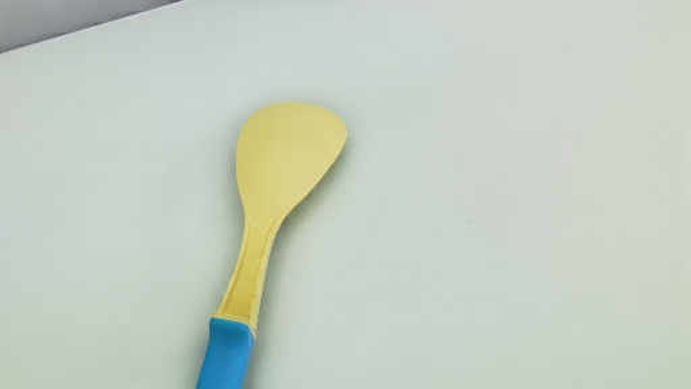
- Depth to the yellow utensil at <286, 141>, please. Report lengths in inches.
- approx. 11.3 inches
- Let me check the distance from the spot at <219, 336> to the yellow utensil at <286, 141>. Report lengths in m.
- approx. 0.080 metres
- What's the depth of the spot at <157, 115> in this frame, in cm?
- approx. 31.4 centimetres
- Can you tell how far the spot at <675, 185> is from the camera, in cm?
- approx. 28.6 centimetres
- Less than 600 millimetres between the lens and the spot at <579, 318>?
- yes
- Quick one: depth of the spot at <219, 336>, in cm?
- approx. 25.0 centimetres
